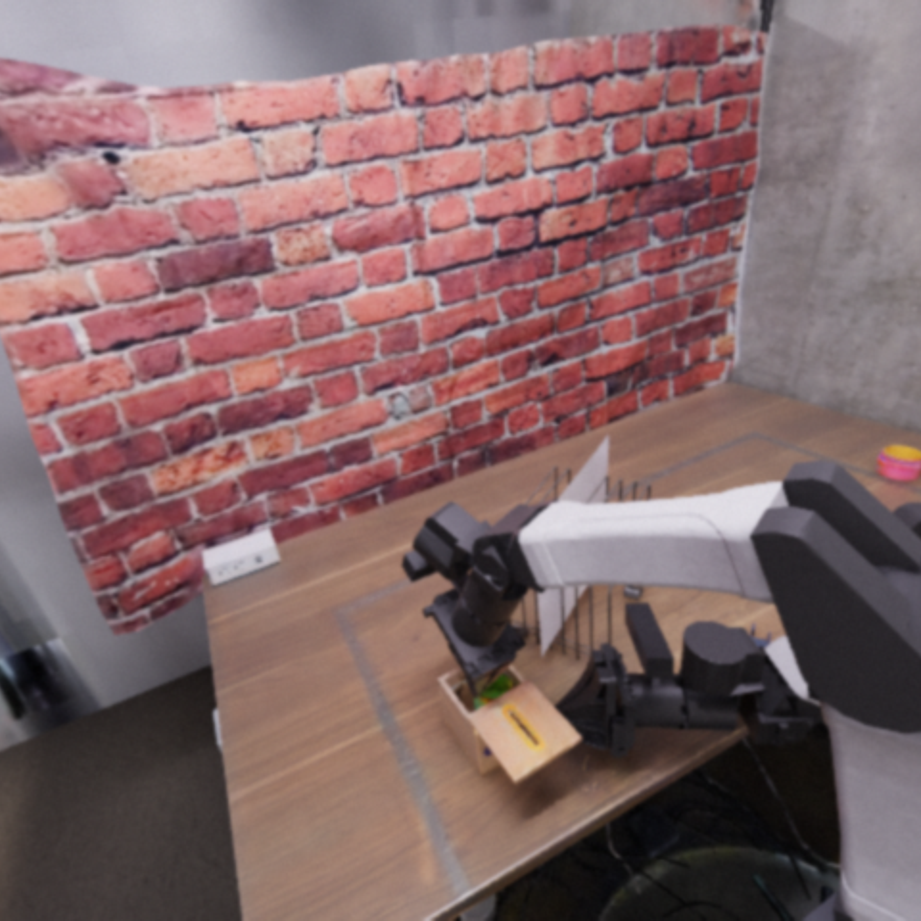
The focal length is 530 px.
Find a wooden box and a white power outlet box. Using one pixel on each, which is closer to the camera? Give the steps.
Wooden box: at (497, 739), depth ~ 57.6 cm
White power outlet box: at (254, 547), depth ~ 105.0 cm
Compare the depths: 57.6 < 105.0
Answer: wooden box
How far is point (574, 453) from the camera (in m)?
1.279
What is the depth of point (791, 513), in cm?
29.0
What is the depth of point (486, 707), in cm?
61.3
